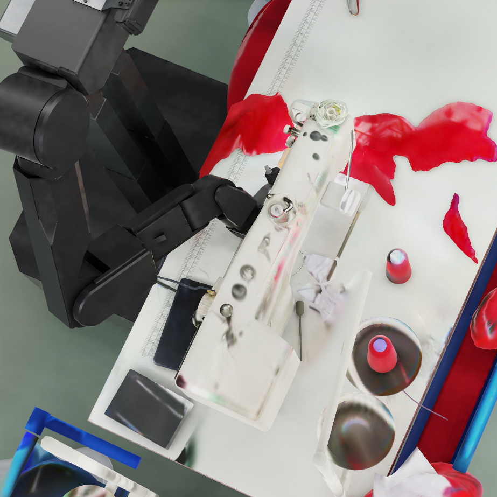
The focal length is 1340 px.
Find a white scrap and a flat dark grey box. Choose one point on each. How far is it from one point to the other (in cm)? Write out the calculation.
White scrap: pixel (315, 294), depth ≈ 245.4 cm
Flat dark grey box: pixel (145, 405), depth ≈ 241.2 cm
Difference across the image ≈ 36.7 cm
Depth difference = 245.4 - 241.2 = 4.2 cm
Straight-line distance = sqrt(difference across the image^2 + depth difference^2) = sqrt(36.7^2 + 4.2^2) = 36.9 cm
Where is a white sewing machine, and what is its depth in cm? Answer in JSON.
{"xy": [247, 319], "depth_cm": 224.1}
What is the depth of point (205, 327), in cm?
224.3
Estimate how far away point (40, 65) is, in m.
1.969
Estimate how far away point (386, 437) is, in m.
2.141
